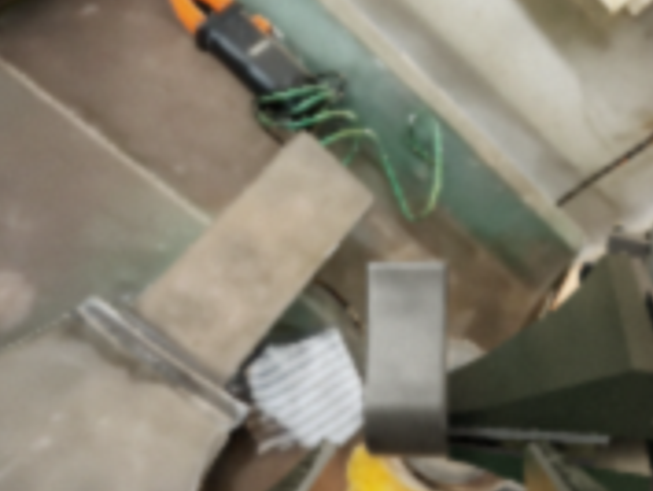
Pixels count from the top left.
Of pixel [71, 356] and the dark curved metal bracket at [418, 400], which is a longer way from the camera?

pixel [71, 356]

Pixel [396, 330] further away than pixel [94, 437]? (Y/N)

N

How far off is pixel [71, 356] from the dark curved metal bracket at [418, 400]? No need to be exact.

7 inches

Distance of pixel [378, 437] from the lens? No need to be exact.

6 inches

Pixel [381, 315] to pixel [94, 437], how far? No need to be exact.

6 inches

How far into the scene is pixel [381, 315], counting from the camera? No need to be exact.

6 inches

